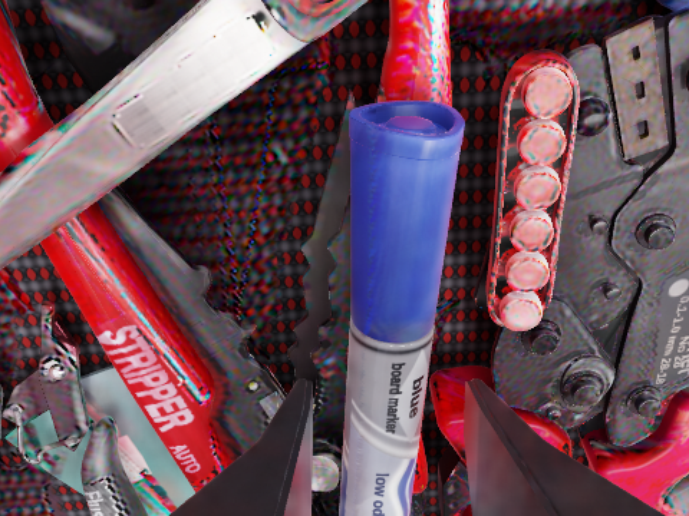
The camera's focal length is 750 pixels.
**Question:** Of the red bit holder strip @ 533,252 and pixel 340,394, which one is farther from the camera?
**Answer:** Pixel 340,394.

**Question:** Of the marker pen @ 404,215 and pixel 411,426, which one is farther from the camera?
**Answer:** Pixel 411,426.

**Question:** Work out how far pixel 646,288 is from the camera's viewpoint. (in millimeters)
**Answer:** Approx. 150 mm.

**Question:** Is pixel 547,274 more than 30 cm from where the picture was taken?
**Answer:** No.

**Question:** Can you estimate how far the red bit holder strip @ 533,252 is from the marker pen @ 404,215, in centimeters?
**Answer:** Approx. 3.1 cm.

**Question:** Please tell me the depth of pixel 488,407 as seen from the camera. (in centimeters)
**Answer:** Approx. 12.5 cm.

